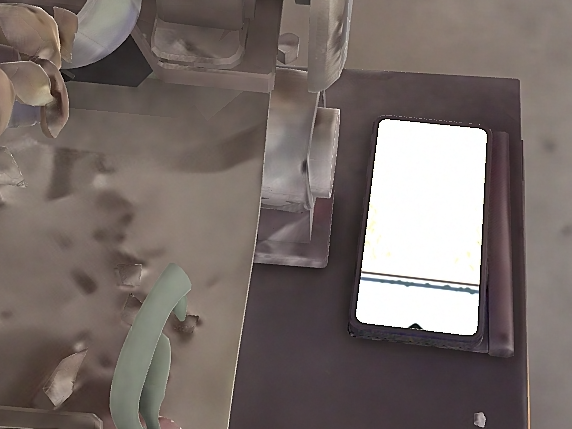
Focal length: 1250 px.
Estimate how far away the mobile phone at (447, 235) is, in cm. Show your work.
Physical size ≈ 8.9 cm
Endpoints: (360, 224), (510, 243)
Size in pixels = √((510 - 360)² + (243 - 224)²) = 151 px
Depth = focal length × physical size / size in pixels = 1250 × 8.9 / 151 = 73.7 cm
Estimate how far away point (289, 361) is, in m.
0.70
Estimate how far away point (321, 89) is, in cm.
47.1
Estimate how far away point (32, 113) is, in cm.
46.5
